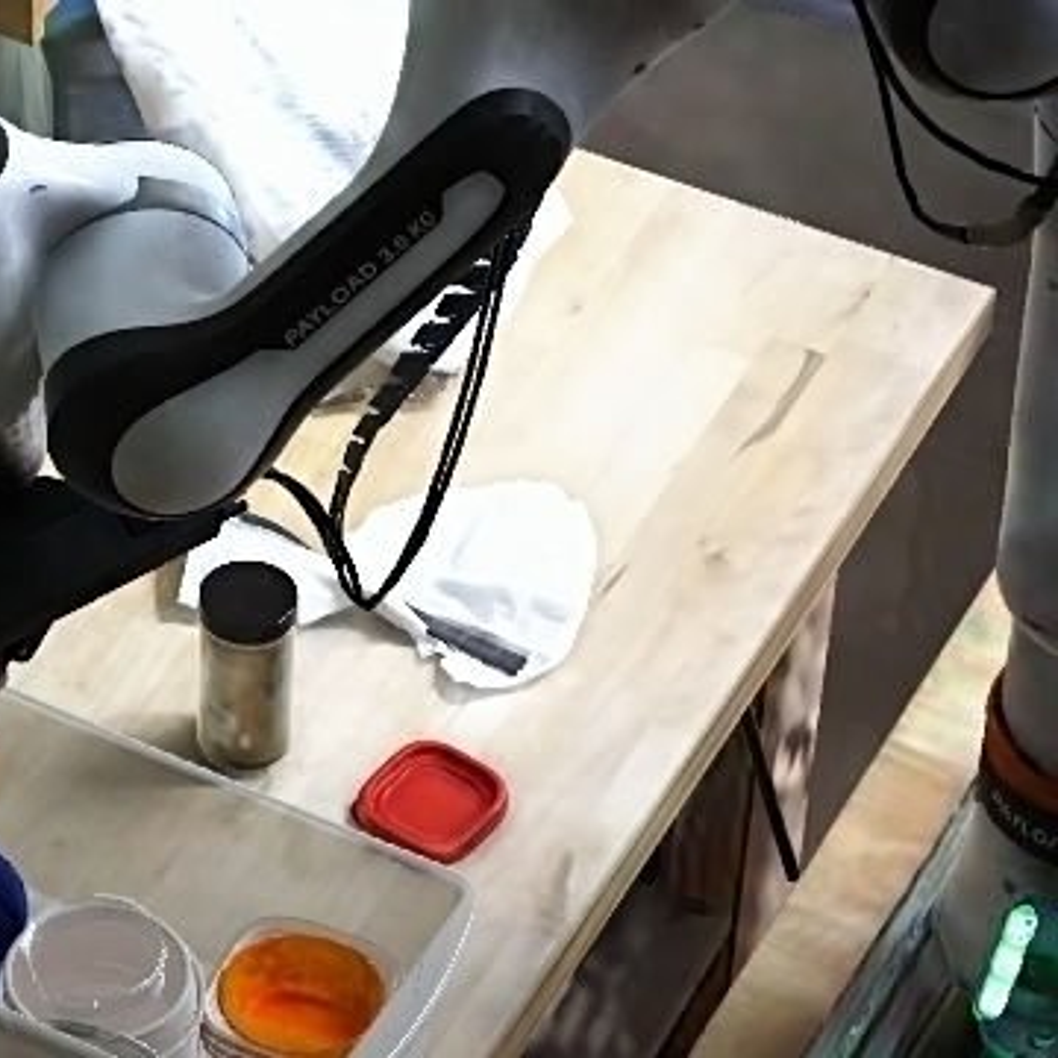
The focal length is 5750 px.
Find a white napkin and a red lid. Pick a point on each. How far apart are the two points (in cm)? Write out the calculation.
White napkin: at (512, 536), depth ~ 299.3 cm
Red lid: at (421, 818), depth ~ 286.1 cm
Offset in the image plane ~ 15.1 cm
Depth offset = 299.3 - 286.1 = 13.2 cm
Straight-line distance = sqrt(offset in the image plane**2 + depth offset**2) = sqrt(15.1**2 + 13.2**2) = 20.1 cm
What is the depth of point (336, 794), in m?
2.878
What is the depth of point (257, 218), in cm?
307.1
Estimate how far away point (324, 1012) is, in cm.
273.0
